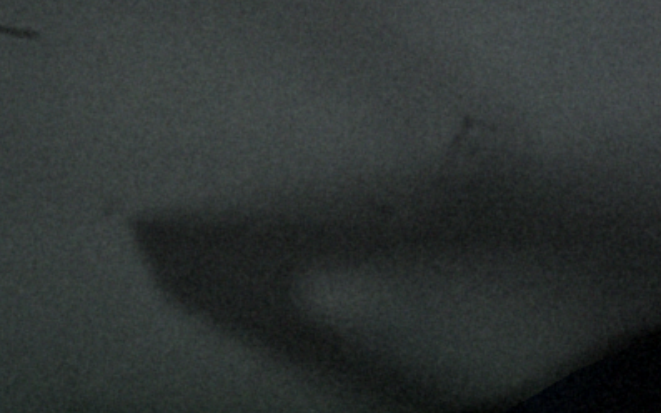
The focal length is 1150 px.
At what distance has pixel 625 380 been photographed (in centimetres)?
16.0

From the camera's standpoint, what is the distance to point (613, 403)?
0.164m

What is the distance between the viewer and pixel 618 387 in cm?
16.1

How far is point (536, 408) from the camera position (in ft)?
0.544

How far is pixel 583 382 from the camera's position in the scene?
161 mm

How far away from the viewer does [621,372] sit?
0.159m

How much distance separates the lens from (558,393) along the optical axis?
163 mm
